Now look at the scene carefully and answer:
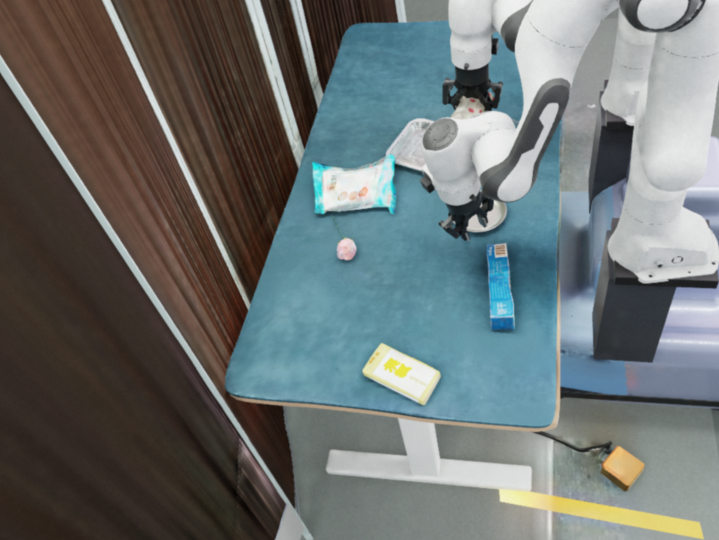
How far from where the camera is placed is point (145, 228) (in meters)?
1.199

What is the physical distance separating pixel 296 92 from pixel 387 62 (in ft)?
0.947

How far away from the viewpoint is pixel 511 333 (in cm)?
146.6

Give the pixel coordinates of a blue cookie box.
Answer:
[500, 317]

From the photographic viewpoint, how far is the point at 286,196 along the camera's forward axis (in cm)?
208.7

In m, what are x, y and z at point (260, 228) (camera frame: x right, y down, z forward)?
(-0.273, -0.113, 1.946)

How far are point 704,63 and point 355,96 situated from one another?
1.115 meters

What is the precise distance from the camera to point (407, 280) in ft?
5.236

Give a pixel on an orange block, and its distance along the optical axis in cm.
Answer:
(625,465), 193.9 cm

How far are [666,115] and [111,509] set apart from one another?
109.8cm

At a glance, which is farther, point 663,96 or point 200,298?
point 200,298

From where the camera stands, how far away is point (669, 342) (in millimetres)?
1768

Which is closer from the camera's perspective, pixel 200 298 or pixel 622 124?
pixel 200 298

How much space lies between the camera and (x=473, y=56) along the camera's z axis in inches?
59.51

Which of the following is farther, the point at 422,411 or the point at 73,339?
the point at 422,411

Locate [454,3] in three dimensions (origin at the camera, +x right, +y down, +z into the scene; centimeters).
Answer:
(19.3, -54.3, 143.8)

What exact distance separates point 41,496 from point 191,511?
0.431m

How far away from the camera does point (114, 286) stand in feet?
3.401

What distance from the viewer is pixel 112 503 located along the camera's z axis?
109.2 cm

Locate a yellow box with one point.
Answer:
(390, 360)
